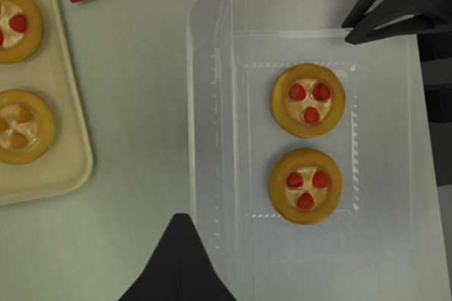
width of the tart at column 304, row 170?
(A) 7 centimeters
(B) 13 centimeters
A
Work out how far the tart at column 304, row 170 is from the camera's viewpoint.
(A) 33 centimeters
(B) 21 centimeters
A
